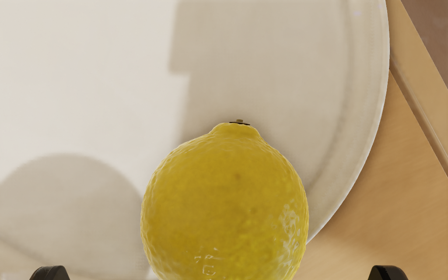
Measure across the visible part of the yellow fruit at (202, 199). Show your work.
Real size ≈ 6.0 cm
Edge pixels: (143, 199), (307, 199)
Size in pixels = 307 − 143 = 164 px
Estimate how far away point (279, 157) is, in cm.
11.7
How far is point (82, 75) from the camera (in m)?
0.164
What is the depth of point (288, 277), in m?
0.110
